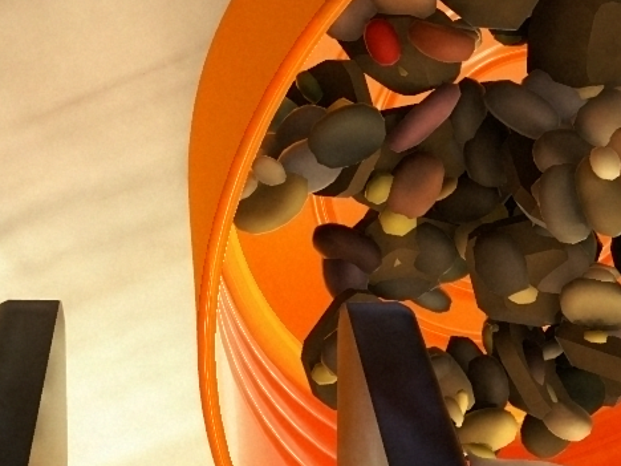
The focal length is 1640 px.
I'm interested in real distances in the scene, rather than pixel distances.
Input: Distance, the spot at x=567, y=401 to the spot at x=616, y=345?
Output: Approx. 17 mm.
Input: Between the spot at x=561, y=185 and the spot at x=588, y=387, which is at greater depth?
Output: The spot at x=588, y=387.
Input: What's the straight distance from the spot at x=588, y=387 over to the spot at x=435, y=222?
Output: Approx. 35 mm.
Input: Roughly how far is the spot at x=561, y=185 from the spot at x=98, y=64 in the actual scene?
Output: Approx. 60 mm.
Input: Distance of the spot at x=98, y=64 from the lens?
Output: Approx. 209 mm.
Input: hey which is further back, the spot at x=567, y=401 or the spot at x=350, y=124
Output: The spot at x=567, y=401.
